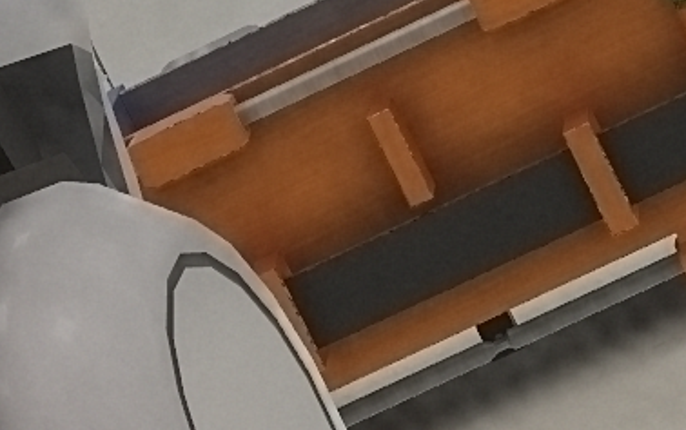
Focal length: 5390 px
Query: Pixel (x=443, y=8) — depth?
Result: Somewhere near 1.5 m.
Query: Let me know the depth of the rod at (x=251, y=109).
Result: About 1.5 m.
Query: does the camera sit more than 2 m from pixel (x=683, y=91)
Result: no
Query: Please tell me the depth of pixel (x=340, y=356) as seen from the camera.
Result: Pixel (x=340, y=356) sits about 1.5 m away.
Query: Could you estimate how far pixel (x=536, y=204) is from the camera?
Result: Somewhere near 1.5 m.
Query: How much distance separates the camera from pixel (x=296, y=220)?
Result: Its depth is about 1.5 m.
